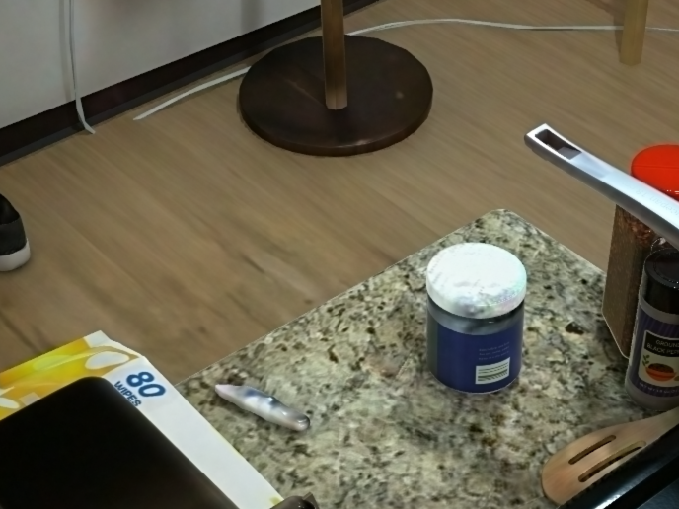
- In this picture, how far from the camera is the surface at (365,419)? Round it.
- Depth: 104 centimeters.
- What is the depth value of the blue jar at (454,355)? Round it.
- Looks like 104 centimeters.
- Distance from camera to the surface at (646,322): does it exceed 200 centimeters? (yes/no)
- No.
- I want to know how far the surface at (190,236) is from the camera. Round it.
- 260 centimeters or so.
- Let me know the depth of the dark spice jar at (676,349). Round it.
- 101 centimeters from the camera.
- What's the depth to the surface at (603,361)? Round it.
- It's roughly 109 centimeters from the lens.
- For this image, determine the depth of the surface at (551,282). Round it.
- Depth: 115 centimeters.
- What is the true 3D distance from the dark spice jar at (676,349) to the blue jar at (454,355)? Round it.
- They're about 15 centimeters apart.
